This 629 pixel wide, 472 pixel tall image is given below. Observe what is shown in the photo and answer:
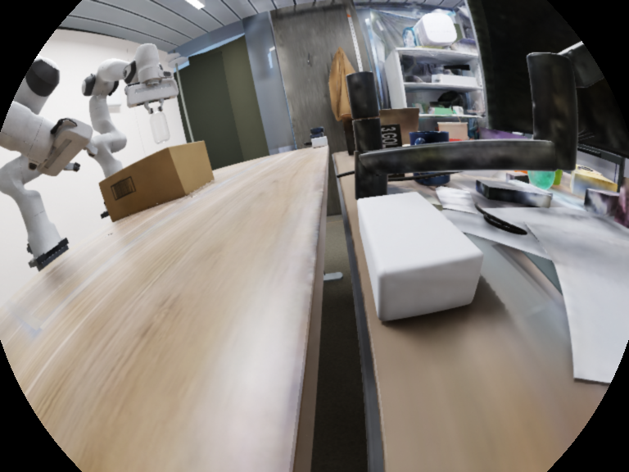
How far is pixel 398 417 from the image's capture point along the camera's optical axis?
0.263 feet

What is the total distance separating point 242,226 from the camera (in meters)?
0.206

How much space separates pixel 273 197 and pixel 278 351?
0.757ft

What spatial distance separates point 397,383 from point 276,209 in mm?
191

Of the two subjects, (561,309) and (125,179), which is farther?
(125,179)

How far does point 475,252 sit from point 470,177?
399 mm

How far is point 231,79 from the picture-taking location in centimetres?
193.2

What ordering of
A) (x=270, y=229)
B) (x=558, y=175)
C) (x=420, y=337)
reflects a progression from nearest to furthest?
(x=420, y=337) → (x=270, y=229) → (x=558, y=175)

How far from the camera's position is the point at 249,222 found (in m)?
0.212

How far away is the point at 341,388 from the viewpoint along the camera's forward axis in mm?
811

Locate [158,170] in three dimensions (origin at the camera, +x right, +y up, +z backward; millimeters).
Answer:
(-396, 165, -469)

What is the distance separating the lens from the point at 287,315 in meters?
0.093

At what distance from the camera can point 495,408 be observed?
6.4 centimetres

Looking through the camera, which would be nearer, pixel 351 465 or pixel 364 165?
pixel 364 165

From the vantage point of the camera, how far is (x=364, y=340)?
0.133 metres

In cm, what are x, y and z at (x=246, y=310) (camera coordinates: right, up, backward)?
(-3.1, -3.5, -9.9)

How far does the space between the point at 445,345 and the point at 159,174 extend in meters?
0.636
